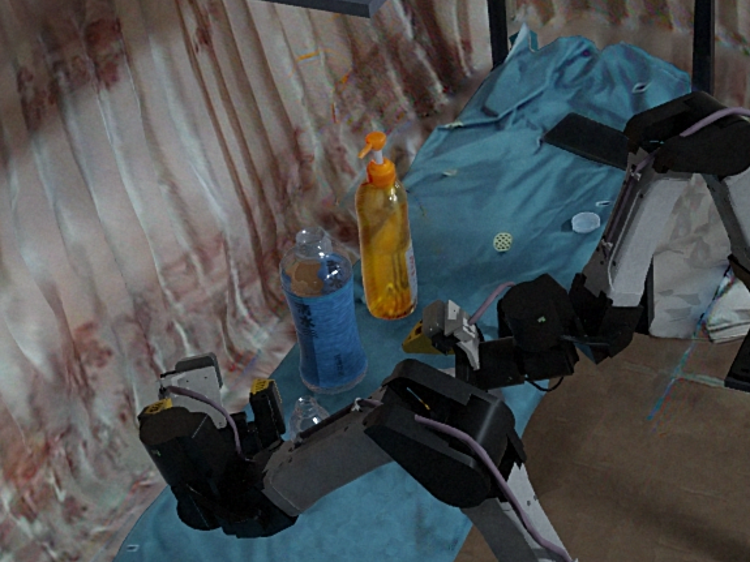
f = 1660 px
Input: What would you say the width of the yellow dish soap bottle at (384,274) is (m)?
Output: 0.07 meters.
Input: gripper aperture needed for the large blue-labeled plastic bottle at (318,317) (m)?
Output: 0.08 meters.
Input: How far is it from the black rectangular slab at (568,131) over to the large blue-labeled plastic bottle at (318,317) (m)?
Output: 0.66 meters.
